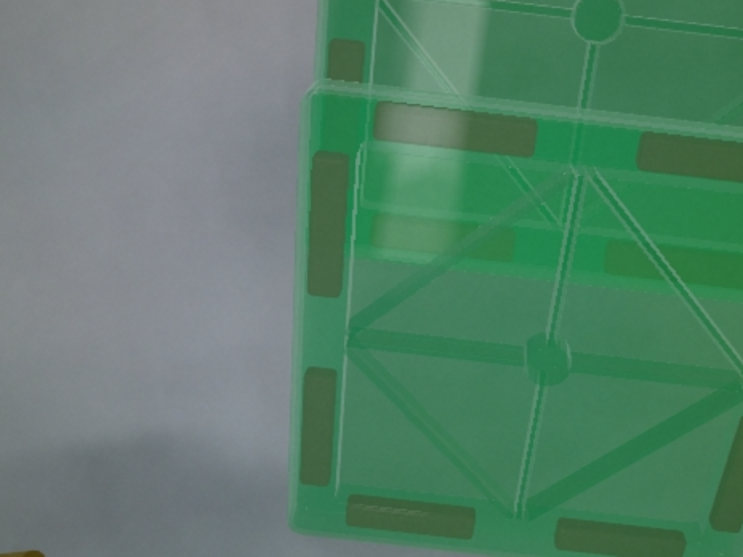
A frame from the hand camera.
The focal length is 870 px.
1. to point at the green tile seen at column 505, row 274 how must the gripper move in left right and up down
Use centimetres.
0.3 centimeters right / 1.4 centimeters up
2. What forward advance puts the fingertips level with the green tile seen at column 505, row 274?
A. 3.5 centimeters
B. 1.8 centimeters
A
3. Tell me if the tool tip is pointed at the spot at column 95, row 404 with no more than 4.3 centimeters of miss.
A. No
B. Yes
A
4. gap between jaw tips and the spot at column 133, row 280?
A. 7.3 centimeters
B. 31.4 centimeters
C. 15.2 centimeters
D. 65.1 centimeters
A
5. How far must I push the gripper forward so the fingertips line up with the spot at column 95, row 404?
A. 4.7 centimeters
B. 19.4 centimeters
C. 9.6 centimeters
A
